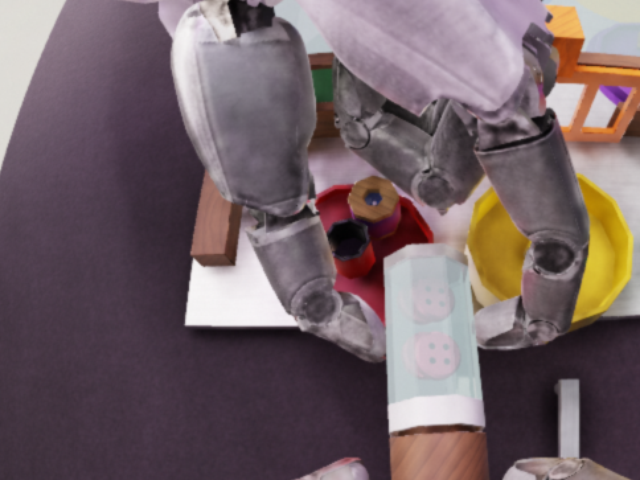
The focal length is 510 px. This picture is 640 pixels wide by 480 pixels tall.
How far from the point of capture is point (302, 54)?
13.8 centimetres

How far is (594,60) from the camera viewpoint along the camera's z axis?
0.646 ft

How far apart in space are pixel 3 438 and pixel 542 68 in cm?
31.6

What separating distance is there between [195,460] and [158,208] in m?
0.137

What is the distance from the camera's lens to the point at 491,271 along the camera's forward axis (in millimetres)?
221

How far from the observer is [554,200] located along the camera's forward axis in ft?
0.382

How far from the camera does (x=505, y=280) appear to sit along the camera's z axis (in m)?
0.218

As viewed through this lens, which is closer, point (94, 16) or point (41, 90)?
point (41, 90)

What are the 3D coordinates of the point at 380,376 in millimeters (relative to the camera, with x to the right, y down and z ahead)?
(26, 61, 221)

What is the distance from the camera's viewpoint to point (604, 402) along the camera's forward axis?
7.65 inches

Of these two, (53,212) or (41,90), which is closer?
(53,212)

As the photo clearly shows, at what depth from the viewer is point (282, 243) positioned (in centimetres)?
14.9

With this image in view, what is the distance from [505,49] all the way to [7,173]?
35.0cm

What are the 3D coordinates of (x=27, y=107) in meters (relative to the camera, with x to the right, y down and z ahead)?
(-0.232, -0.102, 0.350)

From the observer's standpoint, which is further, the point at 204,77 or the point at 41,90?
the point at 41,90

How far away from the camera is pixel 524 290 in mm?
142

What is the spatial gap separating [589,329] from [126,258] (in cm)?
24.2
